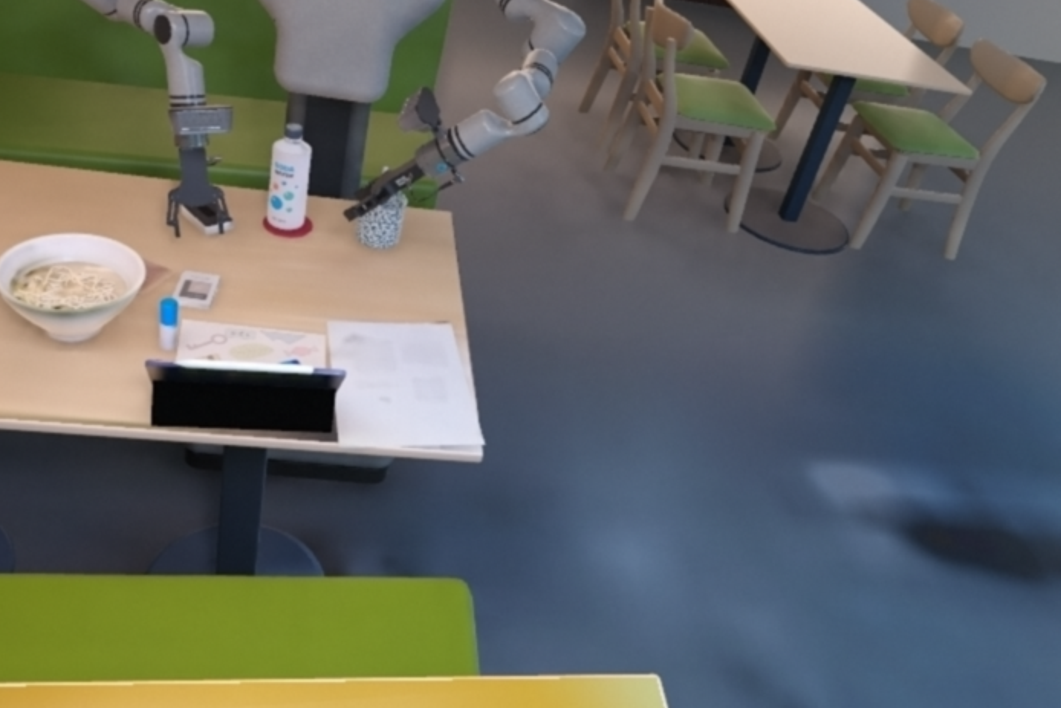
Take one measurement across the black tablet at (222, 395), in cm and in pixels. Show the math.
Physical span ≈ 24.5 cm
Opposite edges: (151, 392), (334, 401)
Apparent span = √((334 - 151)² + (401 - 392)²) = 183 px
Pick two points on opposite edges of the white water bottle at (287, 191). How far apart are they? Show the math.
Physical span ≈ 16.9 cm
Opposite edges: (284, 228), (292, 139)
Apparent span = √((292 - 284)² + (228 - 139)²) = 89 px
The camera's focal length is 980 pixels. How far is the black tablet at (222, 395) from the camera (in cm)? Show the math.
Distance from the camera = focal length × physical span / apparent span = 980 × 24.5 / 183 = 131.2 cm
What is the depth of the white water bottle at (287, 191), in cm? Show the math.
Distance from the camera = focal length × physical span / apparent span = 980 × 16.9 / 89 = 186.1 cm
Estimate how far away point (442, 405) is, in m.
1.484
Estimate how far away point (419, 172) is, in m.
1.563
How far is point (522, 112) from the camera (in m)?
1.476
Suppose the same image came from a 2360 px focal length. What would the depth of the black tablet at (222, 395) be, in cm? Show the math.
Distance from the camera = focal length × physical span / apparent span = 2360 × 24.5 / 183 = 316.0 cm
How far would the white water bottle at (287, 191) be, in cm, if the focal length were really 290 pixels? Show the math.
Distance from the camera = focal length × physical span / apparent span = 290 × 16.9 / 89 = 55.1 cm
